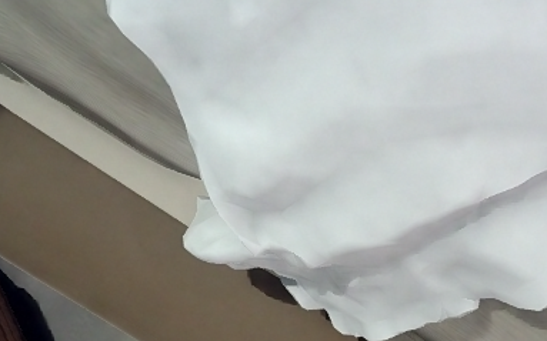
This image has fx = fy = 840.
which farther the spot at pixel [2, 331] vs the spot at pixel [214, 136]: The spot at pixel [2, 331].
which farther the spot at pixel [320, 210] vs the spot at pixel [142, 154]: The spot at pixel [142, 154].
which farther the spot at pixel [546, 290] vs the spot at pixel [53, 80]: The spot at pixel [53, 80].
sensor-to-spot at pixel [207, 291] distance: 42.1 centimetres.
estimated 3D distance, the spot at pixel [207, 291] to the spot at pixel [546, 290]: 20.8 centimetres.
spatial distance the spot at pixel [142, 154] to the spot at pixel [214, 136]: 15.2 centimetres.
